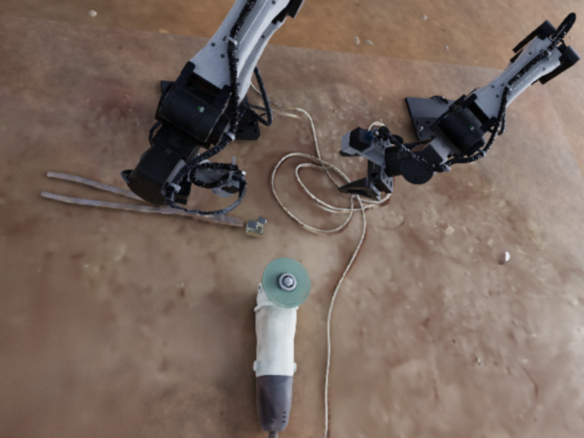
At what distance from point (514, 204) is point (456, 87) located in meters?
0.366

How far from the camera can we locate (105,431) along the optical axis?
31.31 inches

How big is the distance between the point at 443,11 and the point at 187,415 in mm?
1324

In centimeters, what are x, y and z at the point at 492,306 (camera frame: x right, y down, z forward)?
(46.7, 20.3, 117.4)

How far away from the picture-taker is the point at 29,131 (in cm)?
92.3

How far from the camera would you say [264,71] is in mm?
1176

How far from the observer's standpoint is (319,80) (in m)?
1.230

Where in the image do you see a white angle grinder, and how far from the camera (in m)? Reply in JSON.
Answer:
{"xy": [276, 357], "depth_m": 0.873}

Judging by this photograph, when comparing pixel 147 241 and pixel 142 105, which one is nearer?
pixel 147 241

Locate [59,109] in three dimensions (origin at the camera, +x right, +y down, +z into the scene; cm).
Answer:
(-42.6, -20.0, 95.9)

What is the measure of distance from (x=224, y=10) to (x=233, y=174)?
0.582 meters

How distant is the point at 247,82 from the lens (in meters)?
0.901

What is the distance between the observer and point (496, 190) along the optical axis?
1.326m

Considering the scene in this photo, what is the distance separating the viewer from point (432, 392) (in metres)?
1.031

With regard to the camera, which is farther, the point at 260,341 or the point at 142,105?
the point at 142,105

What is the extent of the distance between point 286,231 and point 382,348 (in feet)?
1.006

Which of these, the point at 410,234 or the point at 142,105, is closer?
the point at 142,105

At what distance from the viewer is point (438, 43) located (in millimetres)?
1459
